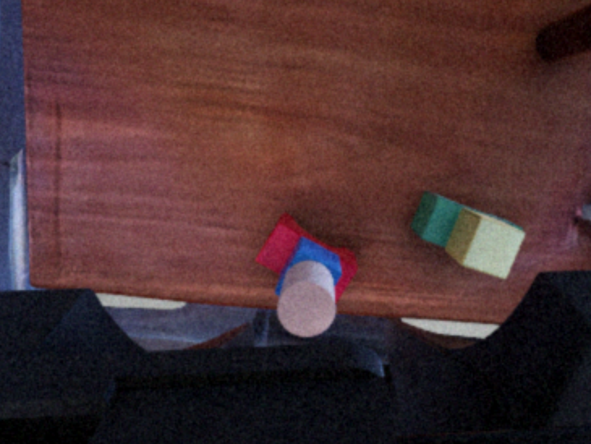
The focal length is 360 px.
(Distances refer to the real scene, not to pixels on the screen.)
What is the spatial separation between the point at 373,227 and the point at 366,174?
40mm

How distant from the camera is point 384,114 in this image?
238mm

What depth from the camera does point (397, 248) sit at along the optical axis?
10.31 inches

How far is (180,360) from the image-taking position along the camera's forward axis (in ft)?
0.140

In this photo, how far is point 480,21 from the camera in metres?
0.217

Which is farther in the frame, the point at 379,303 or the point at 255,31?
the point at 379,303

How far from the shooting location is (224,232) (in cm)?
26.9

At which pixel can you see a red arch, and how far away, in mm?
(272, 251), 236 mm

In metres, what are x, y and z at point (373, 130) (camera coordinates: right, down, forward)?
(0.057, -0.067, 0.242)

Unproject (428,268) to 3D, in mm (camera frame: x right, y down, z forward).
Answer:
(102, 33, 264)

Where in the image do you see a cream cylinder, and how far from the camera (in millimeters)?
[300,281], 177 millimeters

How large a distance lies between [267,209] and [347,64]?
0.385ft

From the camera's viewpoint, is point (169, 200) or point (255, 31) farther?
point (169, 200)

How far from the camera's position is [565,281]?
0.049m

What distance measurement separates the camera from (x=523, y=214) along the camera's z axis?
24.8 centimetres

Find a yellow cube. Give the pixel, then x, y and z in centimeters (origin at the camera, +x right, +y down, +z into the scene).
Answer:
[478, 253], at (10.7, 1.7, 19.8)

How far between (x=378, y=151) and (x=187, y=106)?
0.451 feet

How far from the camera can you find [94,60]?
246 mm

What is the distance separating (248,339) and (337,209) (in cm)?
13.0

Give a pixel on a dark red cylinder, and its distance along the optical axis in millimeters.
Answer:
[572,39], 184 millimeters

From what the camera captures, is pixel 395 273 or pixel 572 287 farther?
pixel 395 273

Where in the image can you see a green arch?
(428, 224)
